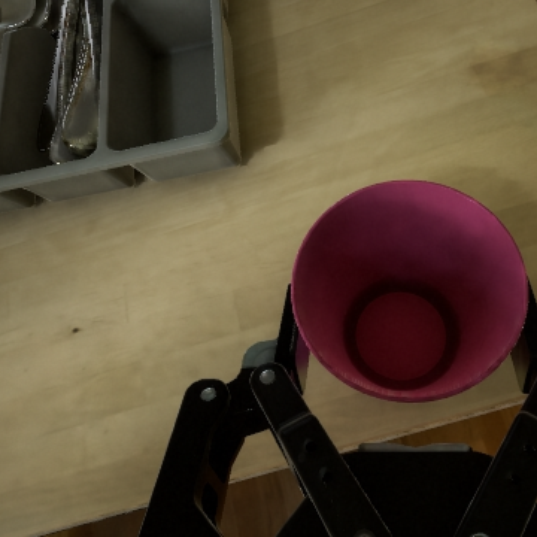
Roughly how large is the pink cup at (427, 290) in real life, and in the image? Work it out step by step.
Actual span ~ 7.8 cm
Edge pixels: (291, 290), (527, 290)
Span in the image = 527 - 291 = 236 px
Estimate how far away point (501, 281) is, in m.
0.17
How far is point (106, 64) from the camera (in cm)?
26.7
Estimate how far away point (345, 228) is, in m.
0.18
